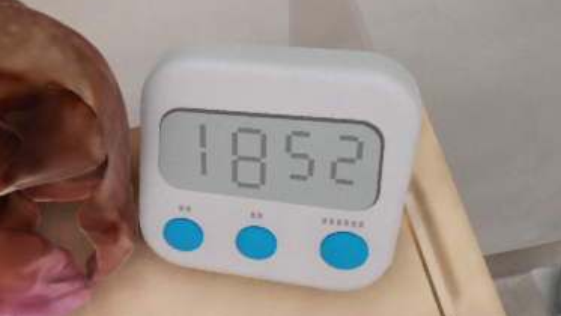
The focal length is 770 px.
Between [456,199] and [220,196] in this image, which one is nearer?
[220,196]

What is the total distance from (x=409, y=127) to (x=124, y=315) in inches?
3.37

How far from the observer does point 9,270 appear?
0.169 metres

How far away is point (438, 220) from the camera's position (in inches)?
7.83

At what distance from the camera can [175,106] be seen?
161mm

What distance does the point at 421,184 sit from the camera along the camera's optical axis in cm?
20.3

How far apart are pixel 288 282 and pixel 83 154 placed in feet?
0.213

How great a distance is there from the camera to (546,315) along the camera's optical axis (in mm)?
364

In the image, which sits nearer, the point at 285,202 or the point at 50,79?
the point at 50,79

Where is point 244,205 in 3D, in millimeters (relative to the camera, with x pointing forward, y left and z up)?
(174, 8, -11)

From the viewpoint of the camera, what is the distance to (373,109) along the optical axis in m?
0.157

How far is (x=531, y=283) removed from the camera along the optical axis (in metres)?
0.373

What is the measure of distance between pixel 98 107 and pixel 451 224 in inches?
3.90

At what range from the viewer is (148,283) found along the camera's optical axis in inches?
7.61

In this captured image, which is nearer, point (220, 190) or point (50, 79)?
point (50, 79)

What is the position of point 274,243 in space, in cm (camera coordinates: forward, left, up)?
(17.8, 0.2, -2.0)

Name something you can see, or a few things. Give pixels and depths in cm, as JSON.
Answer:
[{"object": "white digital timer", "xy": [346, 127], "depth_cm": 15.9}]

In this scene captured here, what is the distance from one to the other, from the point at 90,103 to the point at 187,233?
0.050 meters
